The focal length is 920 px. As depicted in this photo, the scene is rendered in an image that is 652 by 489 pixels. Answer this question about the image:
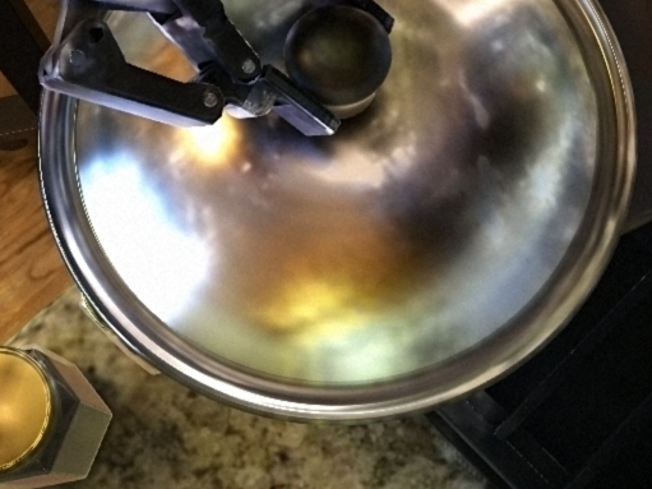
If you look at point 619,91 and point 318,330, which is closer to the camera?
point 318,330

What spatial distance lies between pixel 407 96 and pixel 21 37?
3.277 ft

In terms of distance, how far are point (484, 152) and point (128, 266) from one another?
15.7 cm

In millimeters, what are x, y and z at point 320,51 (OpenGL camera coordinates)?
(-2, 72, -341)

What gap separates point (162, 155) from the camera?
38.1 cm

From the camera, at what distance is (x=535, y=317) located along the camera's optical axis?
1.292 feet

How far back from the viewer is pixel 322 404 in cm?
38.5

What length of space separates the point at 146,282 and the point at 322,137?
98 mm

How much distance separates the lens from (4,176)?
1584mm

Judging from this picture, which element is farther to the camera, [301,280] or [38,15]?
[38,15]

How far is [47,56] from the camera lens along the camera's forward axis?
0.300 meters

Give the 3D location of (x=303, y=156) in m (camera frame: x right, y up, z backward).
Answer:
(-0.009, 0.035, -0.369)

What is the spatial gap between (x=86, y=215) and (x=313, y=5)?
0.134 m

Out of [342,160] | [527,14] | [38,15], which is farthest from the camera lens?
[38,15]

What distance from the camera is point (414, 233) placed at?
14.56 inches

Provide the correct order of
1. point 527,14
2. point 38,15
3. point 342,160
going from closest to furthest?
point 342,160 → point 527,14 → point 38,15

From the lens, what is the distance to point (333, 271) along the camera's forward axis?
0.369 m

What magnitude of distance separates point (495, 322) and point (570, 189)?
66mm

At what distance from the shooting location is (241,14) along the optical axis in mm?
386

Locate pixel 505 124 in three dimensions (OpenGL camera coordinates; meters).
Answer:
(0.074, 0.050, -0.382)

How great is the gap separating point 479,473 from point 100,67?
1.160 ft

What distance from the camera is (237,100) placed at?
1.074 ft

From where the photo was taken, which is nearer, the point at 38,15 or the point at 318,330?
the point at 318,330
